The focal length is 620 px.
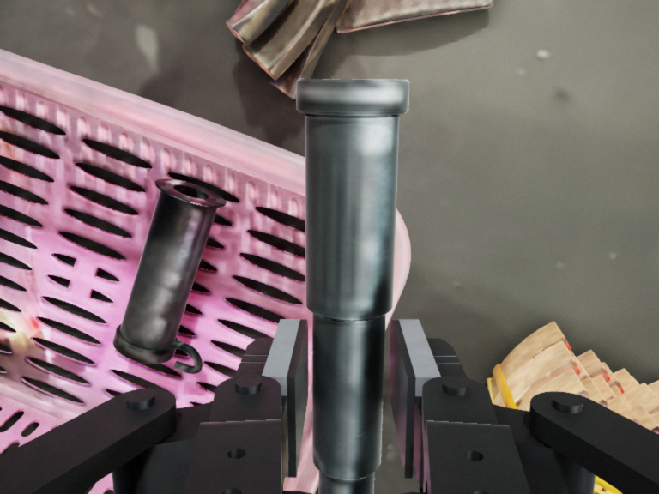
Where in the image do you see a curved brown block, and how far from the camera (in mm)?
(260,19), 246 mm

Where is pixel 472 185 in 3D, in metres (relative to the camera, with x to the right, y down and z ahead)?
(0.064, -0.027, 0.277)

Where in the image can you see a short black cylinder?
(156, 295)

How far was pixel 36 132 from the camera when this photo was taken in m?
0.295

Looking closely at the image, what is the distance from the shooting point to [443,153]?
0.904 feet

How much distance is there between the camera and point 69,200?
300mm

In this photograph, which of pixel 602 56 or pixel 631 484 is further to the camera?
pixel 602 56

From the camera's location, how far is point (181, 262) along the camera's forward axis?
0.271m

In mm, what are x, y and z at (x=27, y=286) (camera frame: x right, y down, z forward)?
(-153, 20, 313)

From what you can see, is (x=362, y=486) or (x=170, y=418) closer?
(x=170, y=418)

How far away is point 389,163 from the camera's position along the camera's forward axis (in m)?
0.136

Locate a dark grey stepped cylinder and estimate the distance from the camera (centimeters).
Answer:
(354, 253), 13.8 centimeters

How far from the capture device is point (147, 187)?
0.293 m

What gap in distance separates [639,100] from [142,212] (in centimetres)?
22.7

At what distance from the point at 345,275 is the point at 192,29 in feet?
0.609

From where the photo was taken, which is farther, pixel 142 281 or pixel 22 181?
pixel 22 181

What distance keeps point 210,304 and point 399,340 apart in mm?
178

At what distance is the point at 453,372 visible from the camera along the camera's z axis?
0.434ft

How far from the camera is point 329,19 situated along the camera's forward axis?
0.825 feet

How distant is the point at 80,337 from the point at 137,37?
153 mm
